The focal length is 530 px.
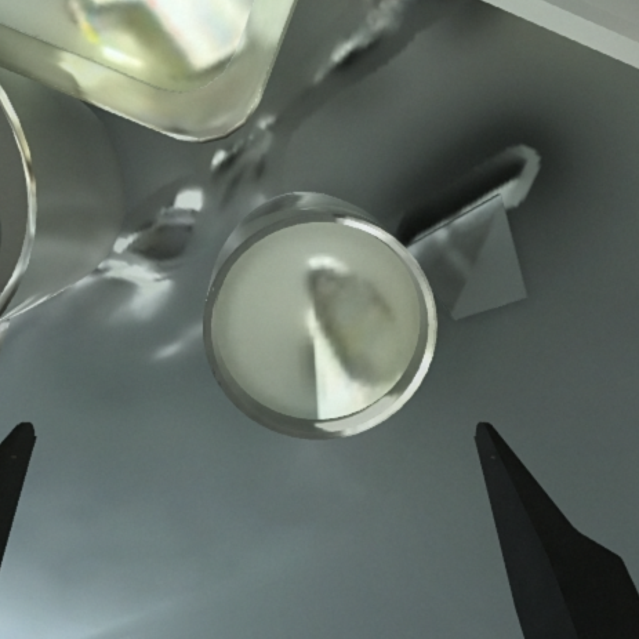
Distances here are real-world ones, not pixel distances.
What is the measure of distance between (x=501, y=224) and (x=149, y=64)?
0.699 ft

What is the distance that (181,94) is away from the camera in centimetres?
18.4

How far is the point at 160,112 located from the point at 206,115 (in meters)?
0.017

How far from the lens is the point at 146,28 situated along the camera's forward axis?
18.4 centimetres

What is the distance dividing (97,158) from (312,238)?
0.426 feet

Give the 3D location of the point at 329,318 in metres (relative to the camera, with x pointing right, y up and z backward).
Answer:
(0.003, 0.001, -0.203)

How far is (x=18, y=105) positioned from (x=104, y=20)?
0.045 m

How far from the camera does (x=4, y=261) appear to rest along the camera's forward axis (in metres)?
0.301

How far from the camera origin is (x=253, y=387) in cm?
20.8

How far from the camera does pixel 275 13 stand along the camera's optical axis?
0.179 meters

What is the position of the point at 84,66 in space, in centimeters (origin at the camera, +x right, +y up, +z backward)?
(-8.4, 9.0, -17.8)

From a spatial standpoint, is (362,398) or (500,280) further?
(500,280)

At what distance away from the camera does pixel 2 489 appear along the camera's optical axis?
0.105 meters

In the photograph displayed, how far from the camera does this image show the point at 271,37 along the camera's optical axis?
0.181 m

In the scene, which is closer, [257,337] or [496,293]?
[257,337]

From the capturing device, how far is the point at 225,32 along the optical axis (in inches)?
7.33

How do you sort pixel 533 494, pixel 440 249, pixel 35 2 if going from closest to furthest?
1. pixel 533 494
2. pixel 35 2
3. pixel 440 249
